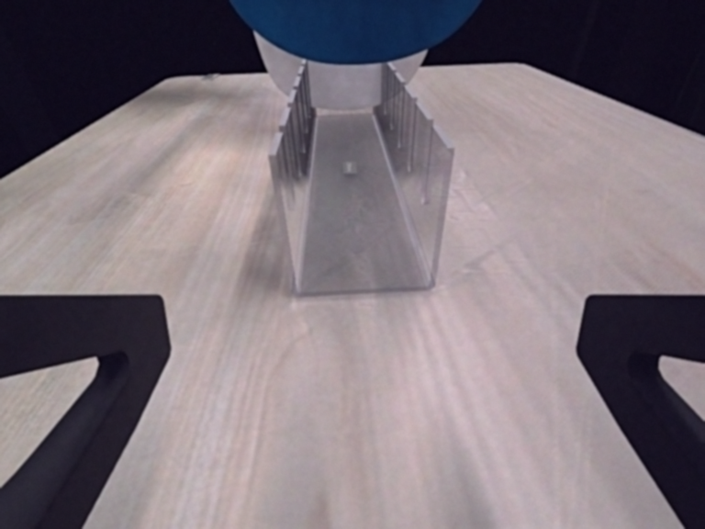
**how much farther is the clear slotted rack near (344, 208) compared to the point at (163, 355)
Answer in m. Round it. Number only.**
0.16

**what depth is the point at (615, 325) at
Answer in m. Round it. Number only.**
0.07

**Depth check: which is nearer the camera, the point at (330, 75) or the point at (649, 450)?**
point at (649, 450)

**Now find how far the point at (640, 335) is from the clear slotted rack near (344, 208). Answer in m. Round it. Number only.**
0.19

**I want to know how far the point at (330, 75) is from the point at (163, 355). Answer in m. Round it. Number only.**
0.30

